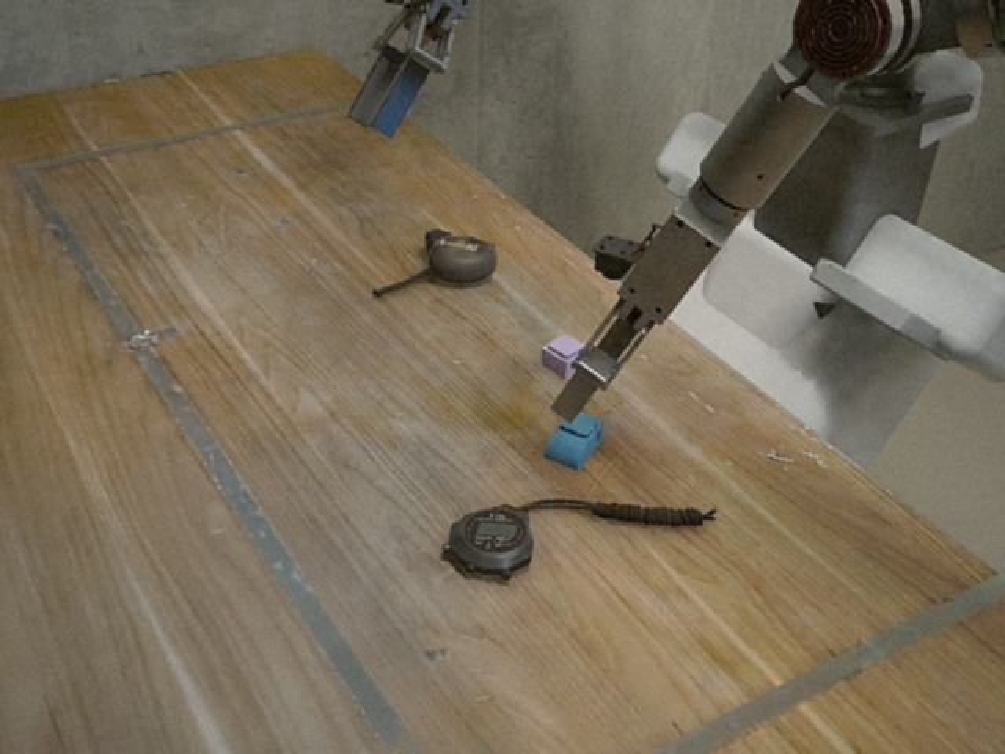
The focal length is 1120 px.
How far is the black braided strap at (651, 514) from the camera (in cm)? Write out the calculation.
Actual size ≈ 9.4 cm
Endpoints: (592, 510), (714, 519)
Size in pixels = √((714 − 592)² + (519 − 510)²) = 122 px
Depth = focal length × actual size ÷ size in pixels = 1120 × 9.4 ÷ 122 = 86.3 cm
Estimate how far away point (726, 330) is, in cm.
139.0
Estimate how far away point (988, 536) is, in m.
2.151
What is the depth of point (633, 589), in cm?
82.1
